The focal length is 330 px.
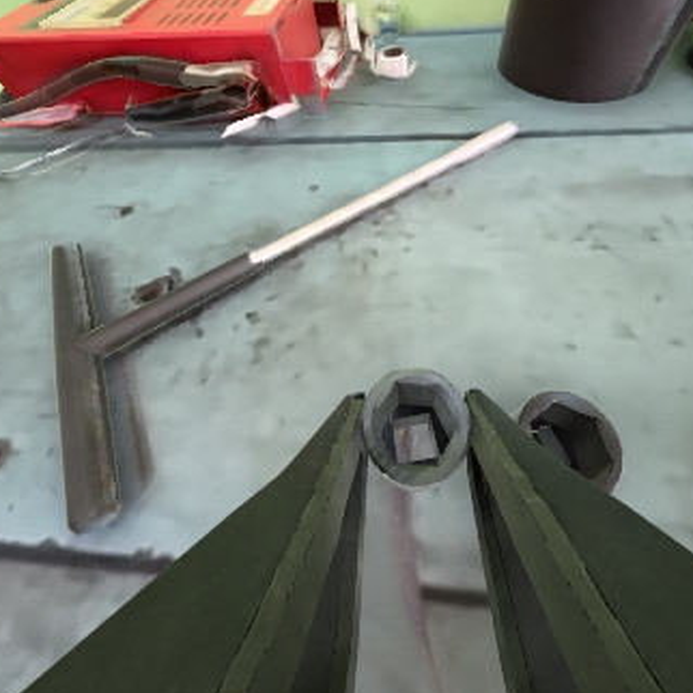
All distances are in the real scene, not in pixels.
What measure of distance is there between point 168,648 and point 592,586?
1.65 inches

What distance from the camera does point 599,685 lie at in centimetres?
3.6

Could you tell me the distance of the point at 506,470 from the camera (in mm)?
56

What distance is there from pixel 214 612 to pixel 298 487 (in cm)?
1.9

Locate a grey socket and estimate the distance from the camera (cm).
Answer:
[416, 407], 10.2 cm

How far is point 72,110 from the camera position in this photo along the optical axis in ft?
0.865

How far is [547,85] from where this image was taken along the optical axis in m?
0.187

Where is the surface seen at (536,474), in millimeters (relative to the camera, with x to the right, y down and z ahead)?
(31, 17, 54)

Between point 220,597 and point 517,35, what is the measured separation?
12.80 inches

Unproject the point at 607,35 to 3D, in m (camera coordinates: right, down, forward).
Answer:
(0.169, -0.201, 0.146)

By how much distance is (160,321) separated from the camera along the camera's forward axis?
0.173 meters

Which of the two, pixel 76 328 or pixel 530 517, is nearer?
pixel 530 517

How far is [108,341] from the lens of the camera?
170 mm

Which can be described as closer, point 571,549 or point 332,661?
point 571,549

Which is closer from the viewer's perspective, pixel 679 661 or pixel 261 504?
pixel 679 661

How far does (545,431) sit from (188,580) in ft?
0.394

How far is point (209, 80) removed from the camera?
0.656 feet

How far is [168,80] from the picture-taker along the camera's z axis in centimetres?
20.6

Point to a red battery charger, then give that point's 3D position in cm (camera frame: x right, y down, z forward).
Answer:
[274, 35], at (-4.6, -21.5, 18.2)
